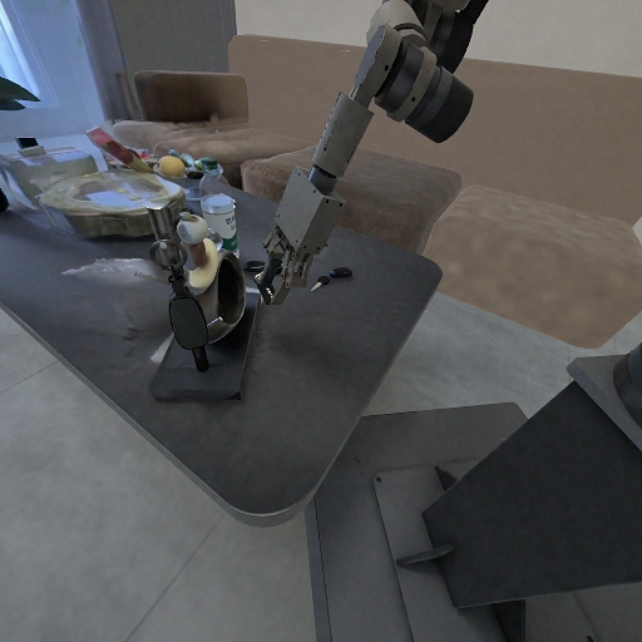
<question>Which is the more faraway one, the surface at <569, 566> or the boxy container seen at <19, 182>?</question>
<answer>The boxy container seen at <19, 182>.</answer>
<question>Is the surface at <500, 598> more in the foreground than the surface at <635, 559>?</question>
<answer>No.</answer>
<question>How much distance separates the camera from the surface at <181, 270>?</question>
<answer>32.6 centimetres.</answer>
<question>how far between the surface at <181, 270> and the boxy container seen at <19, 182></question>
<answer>81.5 centimetres.</answer>
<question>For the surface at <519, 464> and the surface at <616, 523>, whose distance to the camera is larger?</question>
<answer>The surface at <519, 464>.</answer>
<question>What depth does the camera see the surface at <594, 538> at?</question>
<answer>22.3 centimetres.</answer>
